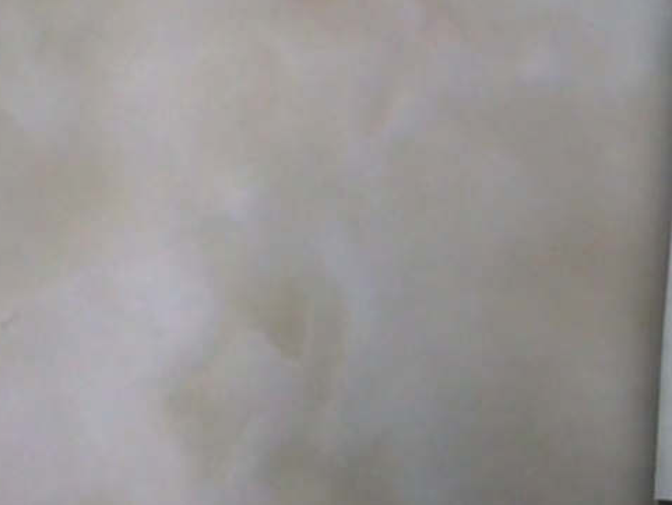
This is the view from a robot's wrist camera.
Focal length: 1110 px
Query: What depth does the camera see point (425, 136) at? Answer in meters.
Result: 0.170 m.
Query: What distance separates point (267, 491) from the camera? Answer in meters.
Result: 0.156 m.
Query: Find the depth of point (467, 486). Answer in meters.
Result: 0.157 m.
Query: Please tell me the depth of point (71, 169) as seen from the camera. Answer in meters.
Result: 0.167 m.
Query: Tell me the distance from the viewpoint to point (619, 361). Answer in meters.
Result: 0.162 m.
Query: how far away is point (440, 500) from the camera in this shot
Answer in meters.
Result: 0.157 m.
